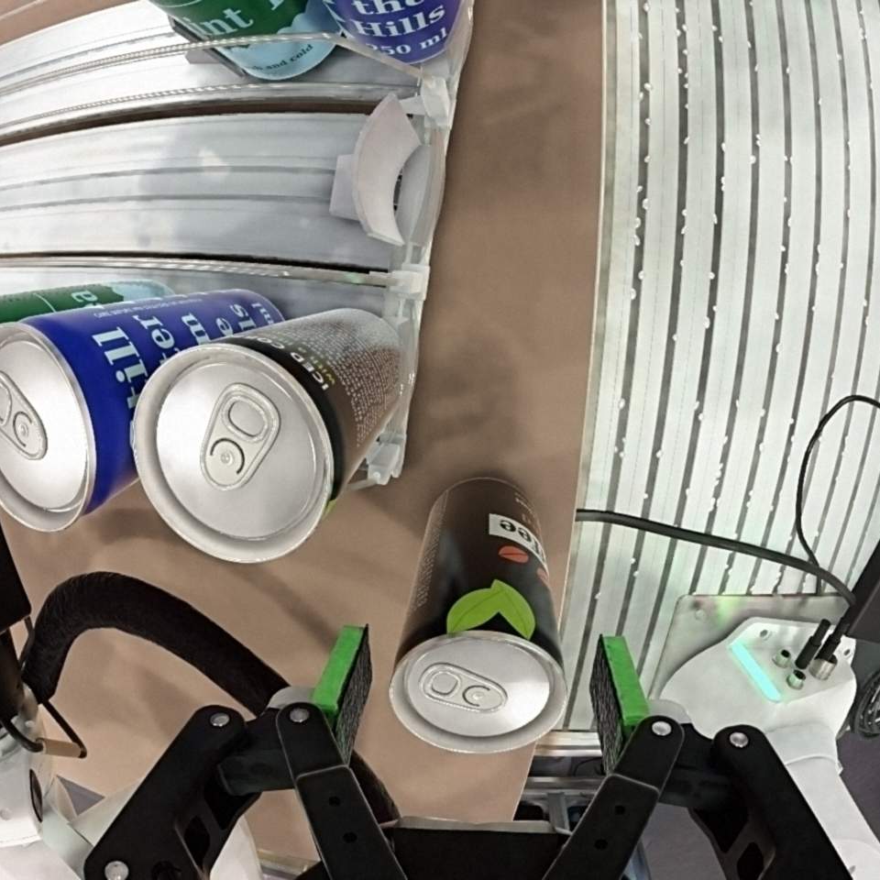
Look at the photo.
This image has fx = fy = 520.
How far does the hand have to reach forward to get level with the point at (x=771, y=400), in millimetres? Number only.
231
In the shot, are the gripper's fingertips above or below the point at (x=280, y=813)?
above
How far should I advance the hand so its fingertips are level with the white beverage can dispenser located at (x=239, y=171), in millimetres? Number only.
79
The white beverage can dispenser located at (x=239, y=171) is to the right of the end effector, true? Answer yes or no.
no
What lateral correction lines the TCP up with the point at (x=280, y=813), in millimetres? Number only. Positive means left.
172
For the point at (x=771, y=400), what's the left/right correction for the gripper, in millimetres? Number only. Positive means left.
-223
